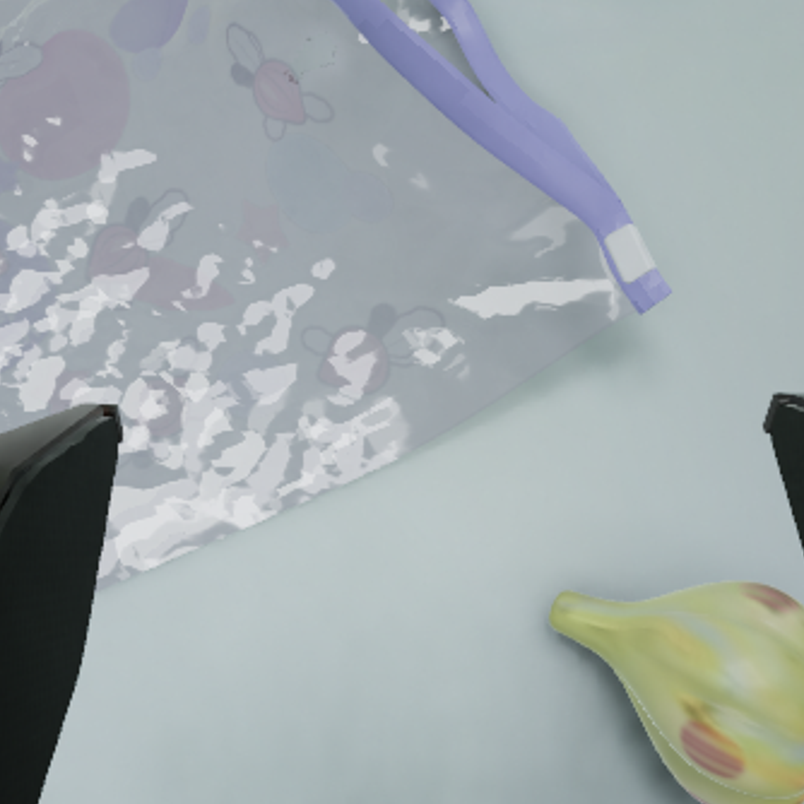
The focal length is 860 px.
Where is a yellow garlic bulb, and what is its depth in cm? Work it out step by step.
Position in the image: (696, 677)
Edges: (647, 733), (803, 606)
Span in the image = √((803 − 647)² + (733 − 606)²) = 201 px
Physical span ≈ 5.3 cm
Depth = focal length × physical span / span in the image = 860 × 5.3 / 201 = 22.7 cm
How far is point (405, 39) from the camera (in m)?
0.226
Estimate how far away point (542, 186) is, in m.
0.252
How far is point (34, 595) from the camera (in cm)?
8.2
